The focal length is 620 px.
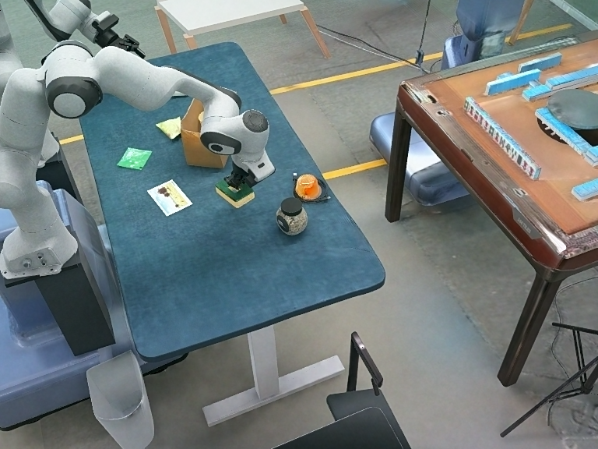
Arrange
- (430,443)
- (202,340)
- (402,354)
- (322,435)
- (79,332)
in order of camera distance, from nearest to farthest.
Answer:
1. (202,340)
2. (322,435)
3. (79,332)
4. (430,443)
5. (402,354)

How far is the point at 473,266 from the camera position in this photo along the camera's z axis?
2.760m

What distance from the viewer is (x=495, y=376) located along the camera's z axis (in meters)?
2.390

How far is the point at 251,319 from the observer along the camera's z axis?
1.691 metres

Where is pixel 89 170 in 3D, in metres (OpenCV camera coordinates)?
(-1.098, -0.283, 3.263)

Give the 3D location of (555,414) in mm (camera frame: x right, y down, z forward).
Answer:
(937, 693, 2279)

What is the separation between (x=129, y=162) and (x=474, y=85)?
1.333 metres

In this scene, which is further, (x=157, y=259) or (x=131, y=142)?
(x=131, y=142)

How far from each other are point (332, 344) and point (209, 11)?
2.025 m

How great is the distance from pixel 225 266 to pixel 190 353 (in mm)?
805

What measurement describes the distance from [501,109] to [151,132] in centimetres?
128.7

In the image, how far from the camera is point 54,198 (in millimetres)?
2071

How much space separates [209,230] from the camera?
1922 millimetres

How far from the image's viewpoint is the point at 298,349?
8.172 ft

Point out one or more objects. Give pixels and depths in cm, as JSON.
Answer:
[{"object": "picture card", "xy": [165, 192], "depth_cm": 204.1}, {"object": "green sachet", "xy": [136, 156], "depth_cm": 215.3}, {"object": "clear jar", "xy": [295, 222], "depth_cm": 184.7}, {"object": "yellow packet", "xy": [175, 125], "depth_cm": 222.9}, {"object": "orange dome lamp", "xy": [309, 191], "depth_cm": 198.7}]

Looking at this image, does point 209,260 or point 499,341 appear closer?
point 209,260

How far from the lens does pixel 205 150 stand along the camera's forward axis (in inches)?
81.22

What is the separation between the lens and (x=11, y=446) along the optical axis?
2.243 meters
